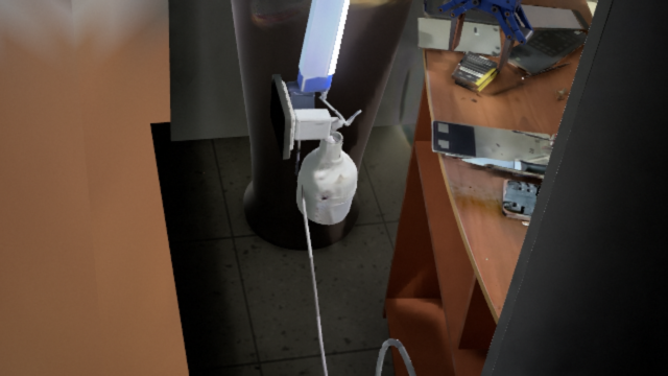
- est. distance pixel 200,302 to the tube light at 317,38 (meters): 1.03
- est. distance pixel 319,8 to pixel 652,165 (meters): 0.75
- est. distance the battery at 473,68 to the white bulb at 321,183 (meters): 0.33
- est. distance pixel 663,253 to pixel 259,194 (meters): 1.77
- est. distance pixel 650,164 to pixel 446,123 (meters): 0.91
